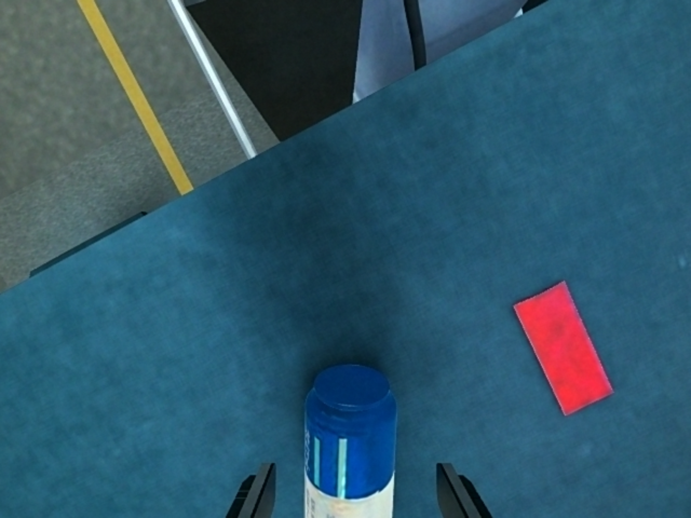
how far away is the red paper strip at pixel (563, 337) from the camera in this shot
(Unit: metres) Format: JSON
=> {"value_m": 0.236}
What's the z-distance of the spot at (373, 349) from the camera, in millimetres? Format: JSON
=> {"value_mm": 237}
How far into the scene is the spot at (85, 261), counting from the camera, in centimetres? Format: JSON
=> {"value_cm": 22.4}
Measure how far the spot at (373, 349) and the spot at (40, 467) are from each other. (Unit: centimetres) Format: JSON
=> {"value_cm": 30.3}
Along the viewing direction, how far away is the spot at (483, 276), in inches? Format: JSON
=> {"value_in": 9.1}
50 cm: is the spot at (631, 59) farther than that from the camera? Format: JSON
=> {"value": false}
